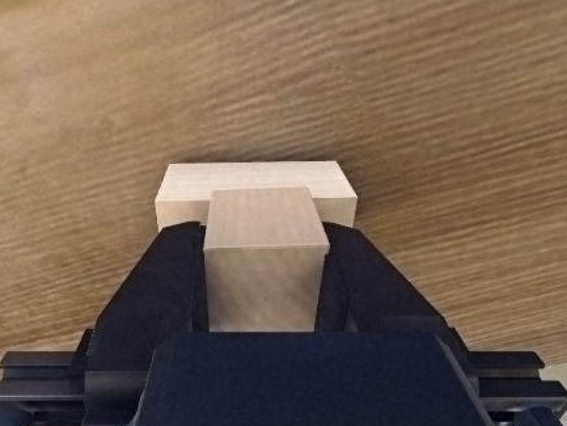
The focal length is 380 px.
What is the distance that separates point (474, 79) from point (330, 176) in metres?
0.058

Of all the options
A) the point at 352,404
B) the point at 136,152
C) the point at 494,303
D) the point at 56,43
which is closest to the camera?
the point at 352,404

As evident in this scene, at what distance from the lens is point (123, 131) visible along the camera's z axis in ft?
0.420

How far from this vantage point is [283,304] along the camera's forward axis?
9.3 centimetres

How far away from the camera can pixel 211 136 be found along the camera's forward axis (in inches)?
5.24

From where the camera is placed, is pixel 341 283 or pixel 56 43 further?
pixel 56 43

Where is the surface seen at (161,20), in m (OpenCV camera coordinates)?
(-0.038, -0.059, 0.113)

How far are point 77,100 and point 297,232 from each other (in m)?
0.090

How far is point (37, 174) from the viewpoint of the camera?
0.131 m

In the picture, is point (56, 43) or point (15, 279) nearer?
point (56, 43)

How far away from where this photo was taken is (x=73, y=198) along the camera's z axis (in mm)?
137

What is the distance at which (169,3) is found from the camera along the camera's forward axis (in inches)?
4.39

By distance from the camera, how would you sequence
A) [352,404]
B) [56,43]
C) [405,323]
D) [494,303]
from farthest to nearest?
[494,303], [56,43], [405,323], [352,404]

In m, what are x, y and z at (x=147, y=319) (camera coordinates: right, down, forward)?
(-0.024, 0.019, 0.063)

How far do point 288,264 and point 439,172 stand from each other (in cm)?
9.1

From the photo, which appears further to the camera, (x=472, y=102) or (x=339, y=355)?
(x=472, y=102)

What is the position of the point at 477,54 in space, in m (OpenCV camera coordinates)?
(0.062, -0.051, 0.132)

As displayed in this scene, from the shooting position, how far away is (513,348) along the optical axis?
8.24 inches

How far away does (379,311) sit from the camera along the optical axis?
71 mm

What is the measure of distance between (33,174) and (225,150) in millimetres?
73

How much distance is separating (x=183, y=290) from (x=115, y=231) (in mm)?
91

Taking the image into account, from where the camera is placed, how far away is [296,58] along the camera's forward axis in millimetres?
125
